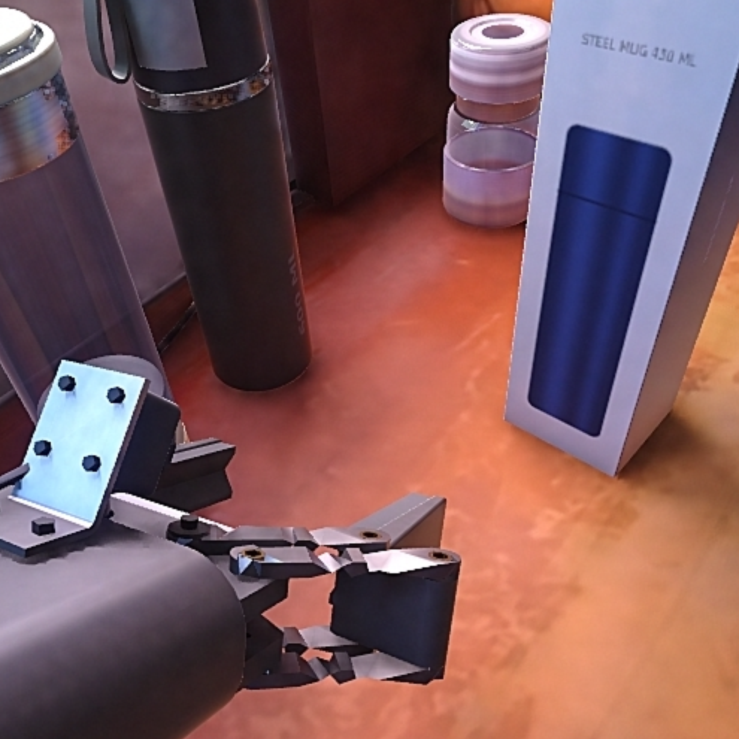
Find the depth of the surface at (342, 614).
19 cm
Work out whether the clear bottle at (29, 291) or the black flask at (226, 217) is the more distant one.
the black flask
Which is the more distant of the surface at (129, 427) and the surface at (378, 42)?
the surface at (378, 42)
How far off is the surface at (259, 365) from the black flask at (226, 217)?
10 cm
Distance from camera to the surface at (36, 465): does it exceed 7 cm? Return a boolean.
true
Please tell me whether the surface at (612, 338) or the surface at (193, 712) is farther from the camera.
the surface at (612, 338)
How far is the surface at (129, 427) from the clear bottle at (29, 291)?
15 cm
